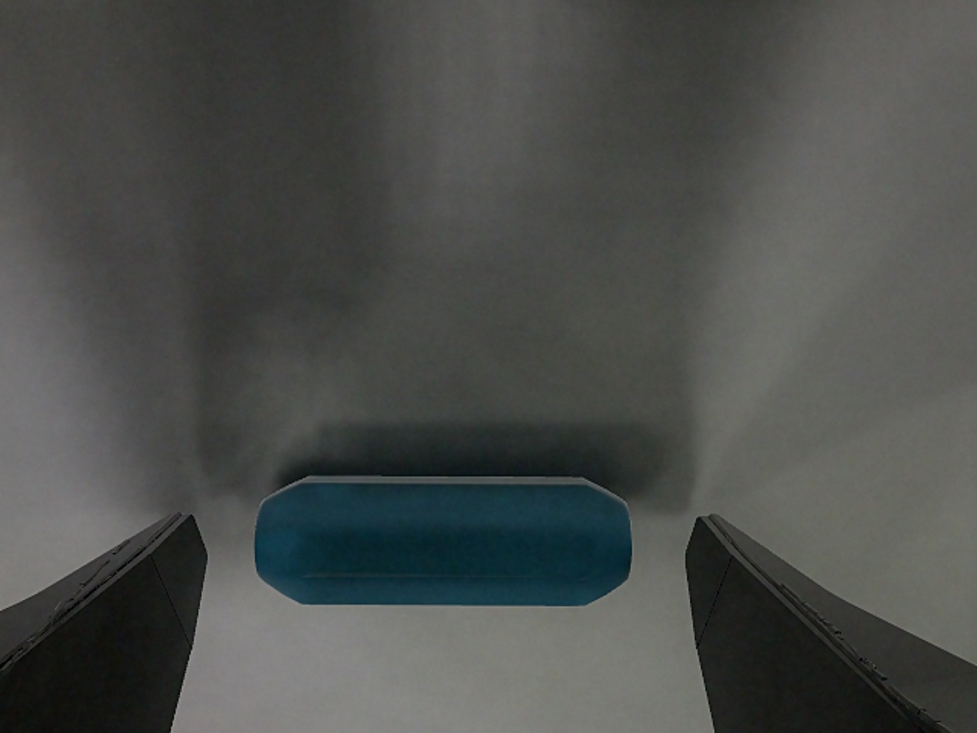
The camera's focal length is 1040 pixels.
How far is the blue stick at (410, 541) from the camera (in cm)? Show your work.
Physical size ≈ 5.1 cm
Edges: (255, 541), (631, 541)
Size in the image = 631 - 255 = 376 px
Depth = focal length · physical size / size in the image = 1040 · 5.1 / 376 = 14.1 cm
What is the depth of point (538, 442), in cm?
14.5
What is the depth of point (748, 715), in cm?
12.1
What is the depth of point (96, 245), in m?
0.117
